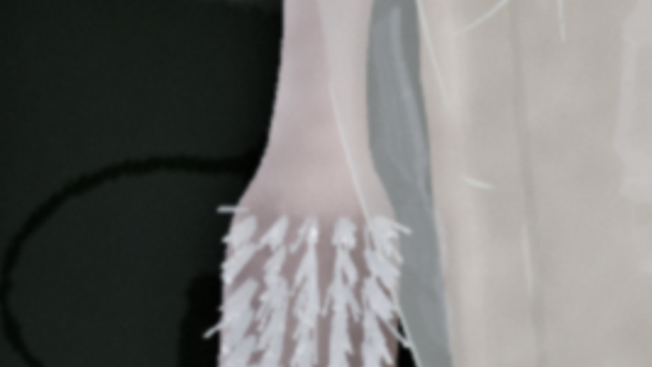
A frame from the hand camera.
(1) Compute the depth of the point at (x=54, y=25) in camera coordinates.
Solution: about 10.7 centimeters
(2) Could you estimate how far the point at (x=64, y=128) is from the camera?
Solution: about 10.7 centimeters
(3) Looking at this photo, what's the depth of the point at (x=223, y=108)?
Solution: about 10.8 centimeters
(4) Estimate the distance from the camera to the point at (x=101, y=199).
Solution: about 10.7 centimeters
(5) what is distance of the point at (x=147, y=353) to the camera
Solution: about 10.7 centimeters
(6) Report the point-to-point distance between the point at (x=279, y=135) and the point at (x=64, y=128).
Solution: about 4.4 centimeters
(7) Distance from the point at (x=101, y=199) to the point at (x=272, y=35)?
Solution: about 4.6 centimeters
(8) Would you say the point at (x=272, y=35) lies more than 24 centimeters from where the camera is? Yes or no?
Solution: no
